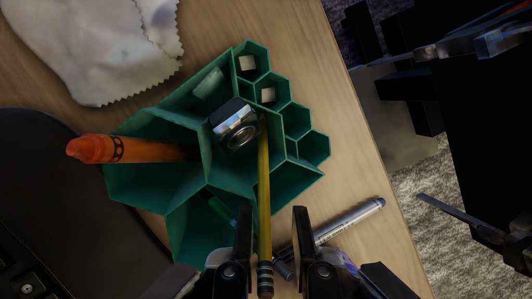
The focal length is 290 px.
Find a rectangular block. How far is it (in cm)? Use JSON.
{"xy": [203, 91], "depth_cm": 20.2}
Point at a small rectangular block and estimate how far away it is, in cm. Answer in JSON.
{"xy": [270, 96], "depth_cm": 23.4}
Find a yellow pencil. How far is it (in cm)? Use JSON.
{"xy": [262, 288], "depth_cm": 12.8}
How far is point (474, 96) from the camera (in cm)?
42.8
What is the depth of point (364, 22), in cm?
90.6
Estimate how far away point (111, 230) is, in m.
0.220
